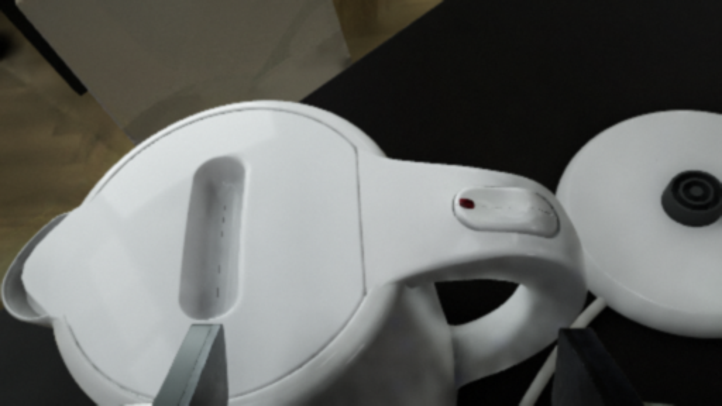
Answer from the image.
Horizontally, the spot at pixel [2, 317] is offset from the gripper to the left.
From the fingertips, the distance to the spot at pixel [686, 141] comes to 26.9 centimetres.
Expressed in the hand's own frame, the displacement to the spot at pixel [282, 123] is 3.5 centimetres left, 3.7 centimetres up and 8.8 centimetres forward.
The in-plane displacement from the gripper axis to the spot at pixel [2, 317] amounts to 23.8 centimetres left and 11.7 centimetres down.
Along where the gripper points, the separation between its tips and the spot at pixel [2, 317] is 23.0 centimetres.
